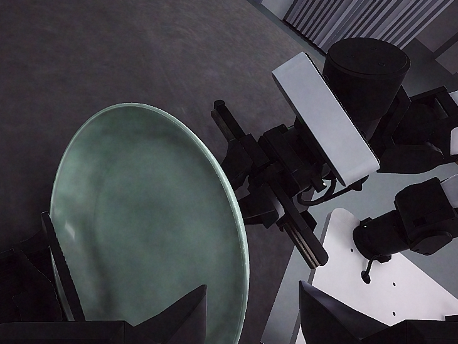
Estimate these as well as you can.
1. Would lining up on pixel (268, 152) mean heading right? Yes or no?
Yes
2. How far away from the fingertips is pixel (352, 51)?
Close to 189mm.
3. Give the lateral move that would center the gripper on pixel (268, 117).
Approximately 50mm right.
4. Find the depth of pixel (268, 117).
Looks like 505mm.
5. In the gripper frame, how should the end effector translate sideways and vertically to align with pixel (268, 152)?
It's 18mm right and 71mm up.
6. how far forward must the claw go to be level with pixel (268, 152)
Still 95mm.
